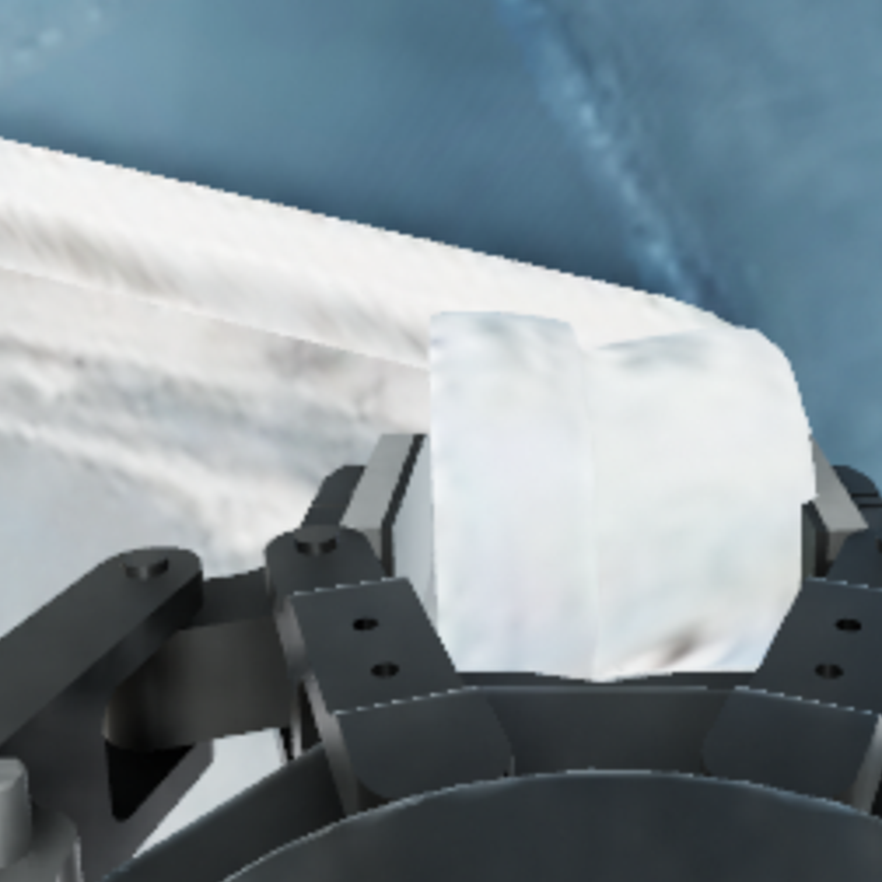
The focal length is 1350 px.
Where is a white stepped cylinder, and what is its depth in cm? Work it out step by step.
Position in the image: (691, 603)
Edge pixels: (595, 506), (815, 496)
Size in the image = √((815 - 595)² + (506 - 496)²) = 220 px
True size ≈ 2.8 cm
Depth = focal length × true size / size in the image = 1350 × 2.8 / 220 = 17.2 cm
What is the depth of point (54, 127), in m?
0.276
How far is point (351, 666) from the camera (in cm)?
12.1
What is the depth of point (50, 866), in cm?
11.3
